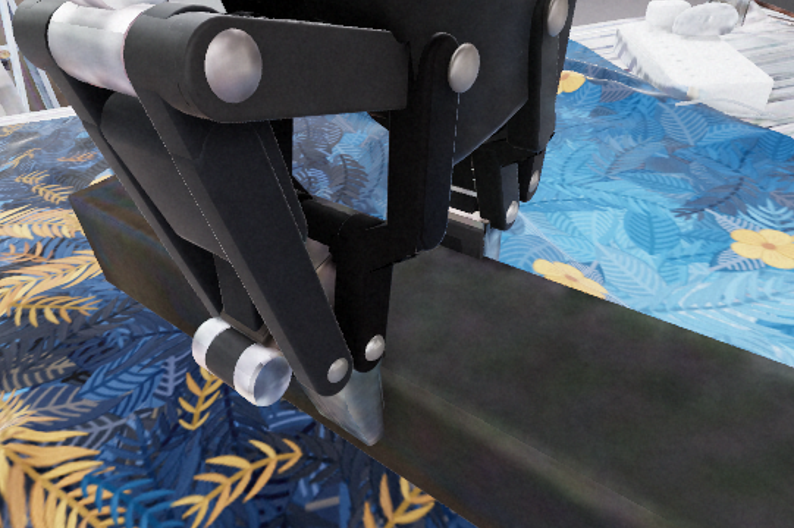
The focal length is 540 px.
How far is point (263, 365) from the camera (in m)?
0.091
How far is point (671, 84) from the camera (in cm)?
45.7
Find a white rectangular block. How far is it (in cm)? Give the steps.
Location: (677, 38)
Edge pixels: (615, 39), (745, 57)
Apparent size = sqrt((745 - 615)^2 + (57 - 39)^2) = 131 px
Real size ≈ 13.7 cm
Depth = focal length * real size / apparent size = 540 * 13.7 / 131 = 56.5 cm
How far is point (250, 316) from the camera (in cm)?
9.3
